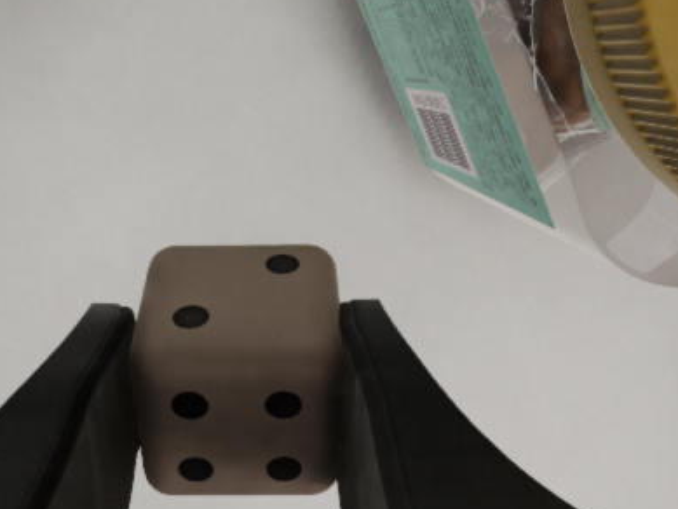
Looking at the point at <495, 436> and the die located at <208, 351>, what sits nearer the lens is the die located at <208, 351>.
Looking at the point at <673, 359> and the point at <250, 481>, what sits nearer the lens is the point at <250, 481>.
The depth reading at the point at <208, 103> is 24.1 cm.
